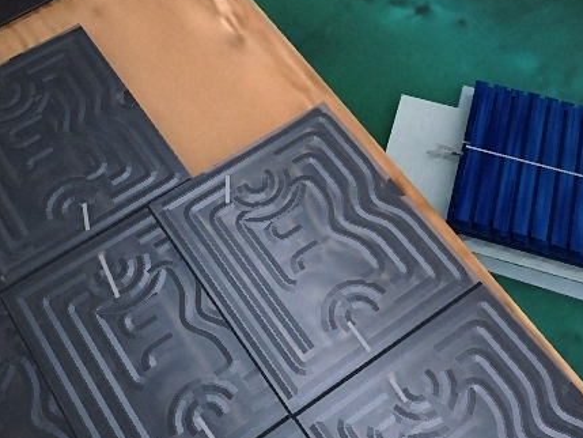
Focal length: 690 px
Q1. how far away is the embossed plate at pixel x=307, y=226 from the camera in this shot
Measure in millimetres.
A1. 214 mm.

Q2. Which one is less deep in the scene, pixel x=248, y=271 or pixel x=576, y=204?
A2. Pixel x=248, y=271.

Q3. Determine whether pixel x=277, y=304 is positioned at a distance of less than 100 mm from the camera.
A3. No.

